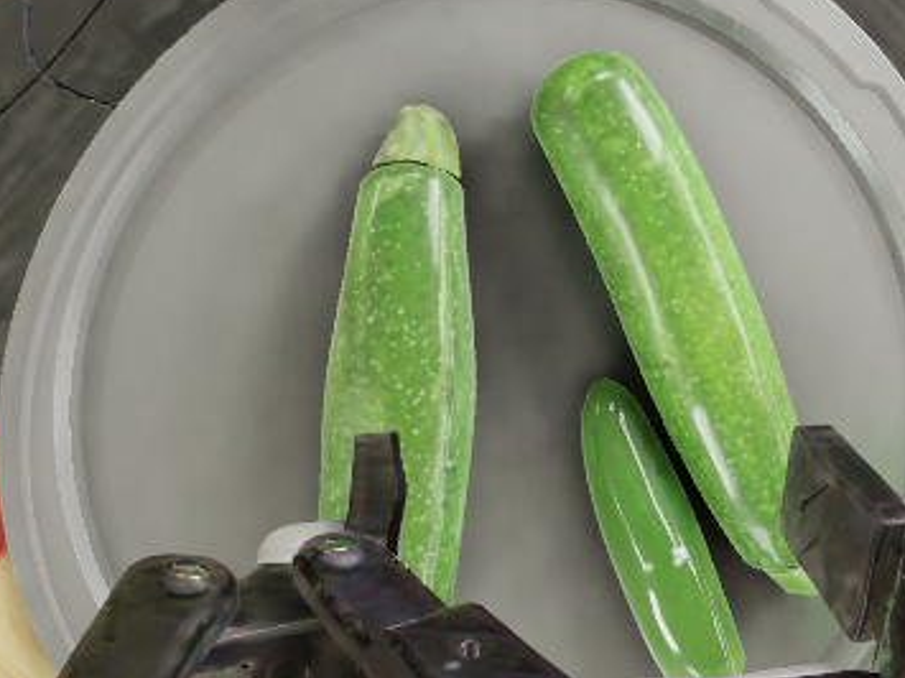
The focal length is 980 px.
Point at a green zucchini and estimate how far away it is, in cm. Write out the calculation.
Pixel: (735, 434)
Edge pixels: (632, 352), (757, 298)
Size in pixels = √((757 - 632)² + (352 - 298)²) = 136 px
Real size ≈ 4.1 cm
Distance = focal length × real size / size in pixels = 980 × 4.1 / 136 = 29.5 cm
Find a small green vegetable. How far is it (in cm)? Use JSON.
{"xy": [702, 648], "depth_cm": 28.0}
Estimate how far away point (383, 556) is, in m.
0.12
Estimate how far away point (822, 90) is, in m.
0.30
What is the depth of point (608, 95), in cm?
27.2
